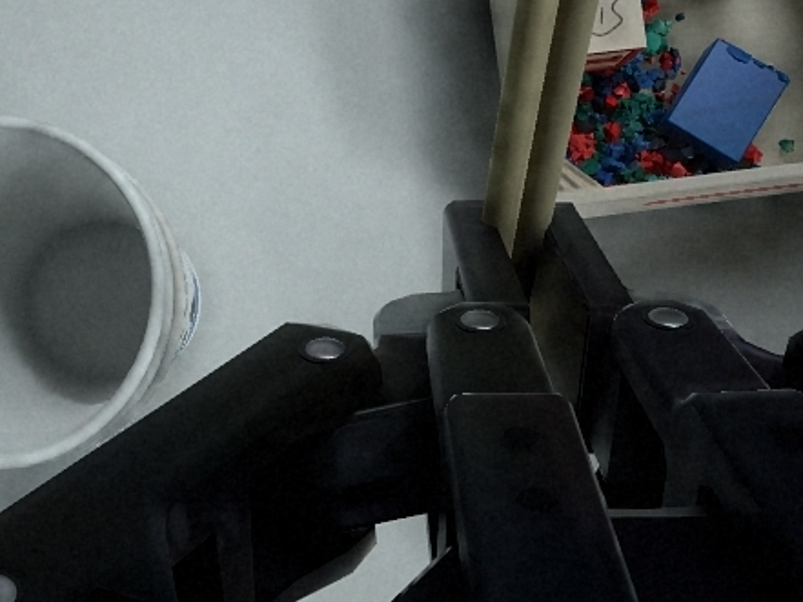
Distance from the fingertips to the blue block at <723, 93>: 0.25 metres.
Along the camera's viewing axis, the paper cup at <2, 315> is 0.37 metres out.
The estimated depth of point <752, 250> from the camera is 0.40 metres.
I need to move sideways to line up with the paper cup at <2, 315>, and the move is 0.13 metres left.
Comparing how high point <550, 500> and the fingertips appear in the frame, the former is lower.
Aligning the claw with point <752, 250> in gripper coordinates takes 0.13 metres right and 0.09 metres down.
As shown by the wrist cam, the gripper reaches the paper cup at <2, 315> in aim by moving down.
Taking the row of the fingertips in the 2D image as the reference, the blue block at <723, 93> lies above it.
